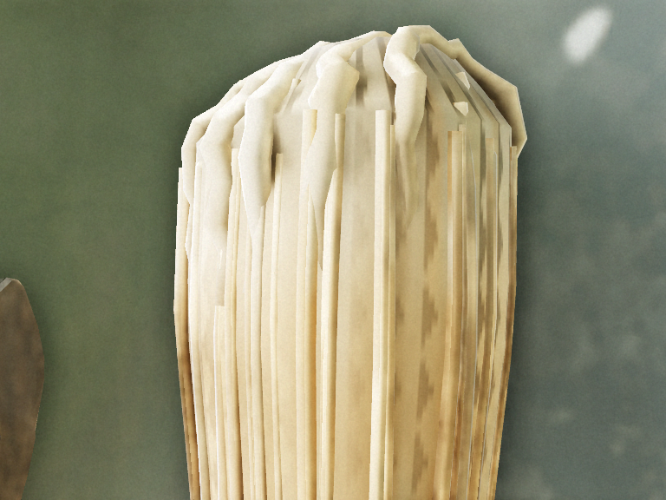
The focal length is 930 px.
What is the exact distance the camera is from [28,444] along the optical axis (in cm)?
10.4

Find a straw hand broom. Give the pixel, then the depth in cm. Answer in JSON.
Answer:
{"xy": [340, 246], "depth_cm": 9.0}

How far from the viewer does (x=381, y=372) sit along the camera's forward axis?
3.59 inches

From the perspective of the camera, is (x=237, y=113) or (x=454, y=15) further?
(x=454, y=15)

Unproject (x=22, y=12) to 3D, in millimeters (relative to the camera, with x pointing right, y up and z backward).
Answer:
(-42, 32, -126)

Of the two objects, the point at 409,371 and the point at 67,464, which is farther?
the point at 67,464

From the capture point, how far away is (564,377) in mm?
131

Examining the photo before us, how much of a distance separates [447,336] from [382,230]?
13mm

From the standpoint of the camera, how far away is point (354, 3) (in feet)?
0.417

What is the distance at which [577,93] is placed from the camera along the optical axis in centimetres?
12.8

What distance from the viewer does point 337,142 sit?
89 mm

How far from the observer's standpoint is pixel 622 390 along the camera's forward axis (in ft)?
0.430

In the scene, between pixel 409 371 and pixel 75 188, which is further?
pixel 75 188

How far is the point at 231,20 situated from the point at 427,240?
0.169 feet

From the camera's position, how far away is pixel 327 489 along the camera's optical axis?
9.3cm

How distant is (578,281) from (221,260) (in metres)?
0.057

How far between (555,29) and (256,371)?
6.7cm

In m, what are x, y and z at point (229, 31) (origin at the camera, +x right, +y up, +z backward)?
(-0.014, 0.030, -0.127)
